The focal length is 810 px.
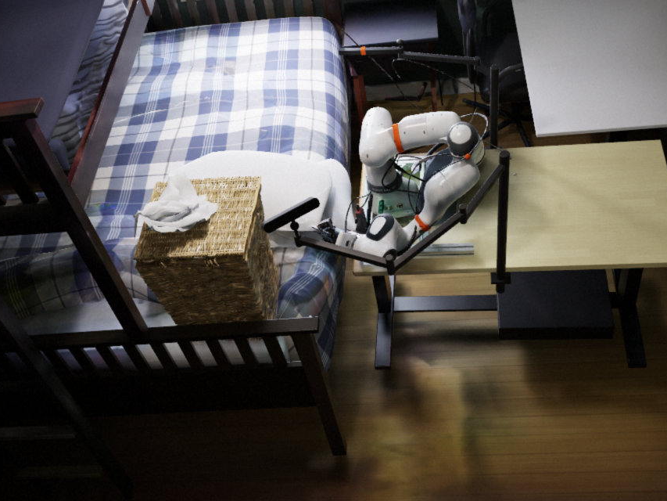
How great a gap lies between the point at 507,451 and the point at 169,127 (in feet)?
6.742

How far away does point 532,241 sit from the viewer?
2.929 meters

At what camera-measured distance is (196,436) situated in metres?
3.469

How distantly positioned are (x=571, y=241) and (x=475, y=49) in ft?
4.182

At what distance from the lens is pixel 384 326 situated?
3.553 meters

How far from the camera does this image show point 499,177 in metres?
2.496

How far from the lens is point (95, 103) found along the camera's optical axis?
254.9 centimetres

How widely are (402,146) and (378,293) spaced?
2.898 ft

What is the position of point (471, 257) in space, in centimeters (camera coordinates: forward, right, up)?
(292.4, 50.1, -2.7)

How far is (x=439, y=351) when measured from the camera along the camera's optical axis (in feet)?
11.716

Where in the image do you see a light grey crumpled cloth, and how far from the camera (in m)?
[188,200], 2.599 m

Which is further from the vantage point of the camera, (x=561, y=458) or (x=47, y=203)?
(x=561, y=458)

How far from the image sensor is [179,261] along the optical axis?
249.9cm

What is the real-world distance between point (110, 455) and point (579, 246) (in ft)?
6.445

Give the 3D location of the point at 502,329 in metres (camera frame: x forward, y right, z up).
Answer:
(3.348, 0.700, -0.326)

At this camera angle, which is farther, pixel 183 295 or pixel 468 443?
pixel 468 443

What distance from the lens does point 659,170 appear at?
120.31 inches

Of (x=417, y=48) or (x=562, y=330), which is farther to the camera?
(x=417, y=48)
